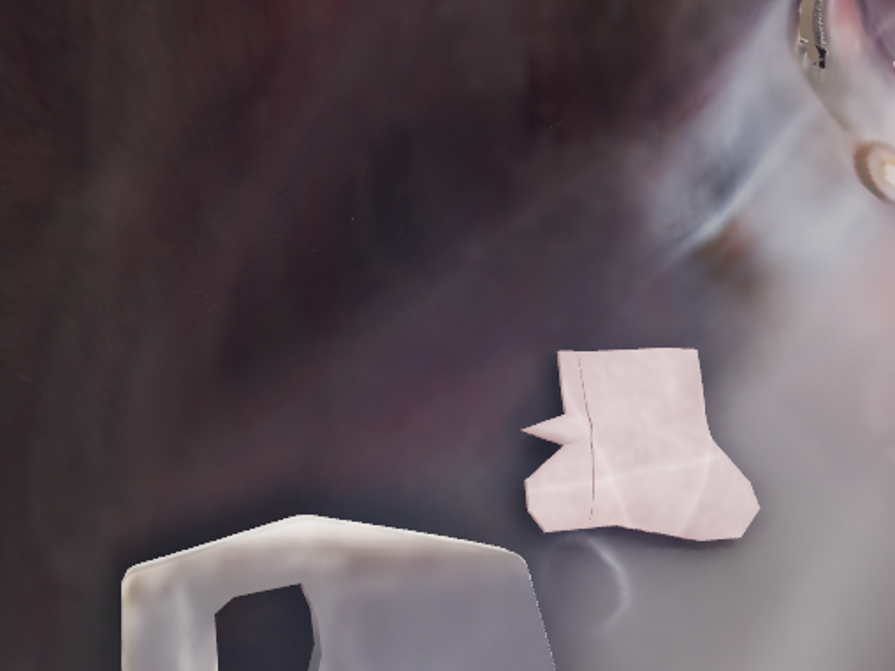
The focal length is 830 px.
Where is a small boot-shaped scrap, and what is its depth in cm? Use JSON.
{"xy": [653, 399], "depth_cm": 23.2}
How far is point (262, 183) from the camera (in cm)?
15.6
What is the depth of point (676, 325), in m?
0.259
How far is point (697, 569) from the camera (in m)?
0.229
